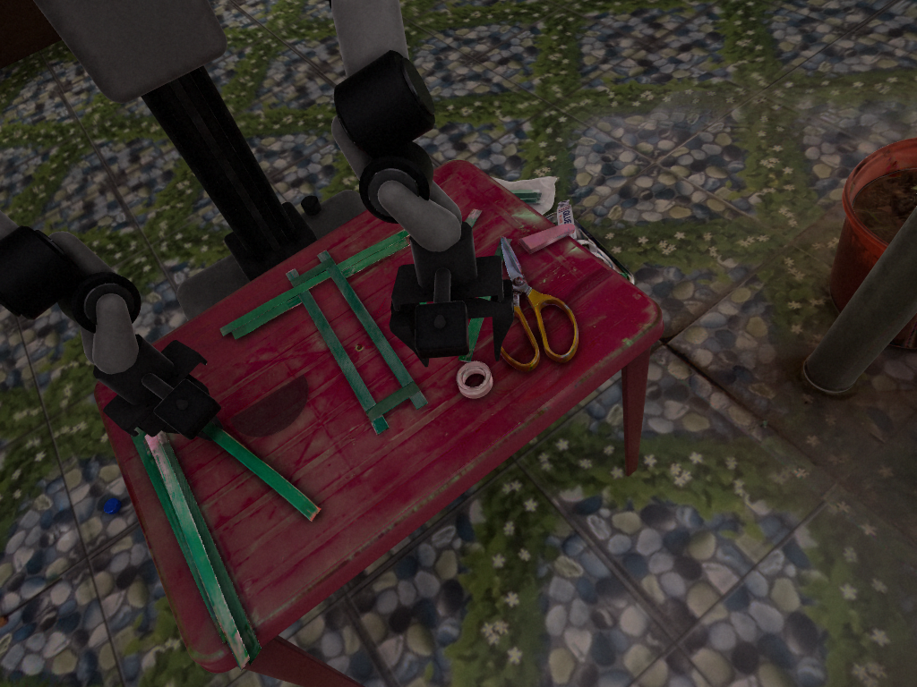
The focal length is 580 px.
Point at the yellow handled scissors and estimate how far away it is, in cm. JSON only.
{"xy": [513, 272], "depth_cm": 73.3}
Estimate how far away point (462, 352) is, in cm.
46.7
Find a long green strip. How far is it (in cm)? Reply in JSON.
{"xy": [281, 484], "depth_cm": 62.2}
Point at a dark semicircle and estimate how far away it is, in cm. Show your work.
Pixel: (250, 421)
Endpoints: (241, 433), (307, 392)
Apparent size = sqrt((307 - 241)^2 + (433 - 392)^2) = 78 px
Actual size: about 8.8 cm
Depth = focal length * actual size / apparent size = 580 * 8.8 / 78 = 65.4 cm
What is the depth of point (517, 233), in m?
0.782
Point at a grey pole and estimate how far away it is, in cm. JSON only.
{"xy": [872, 305], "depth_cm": 89.1}
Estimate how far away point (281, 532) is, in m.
0.603
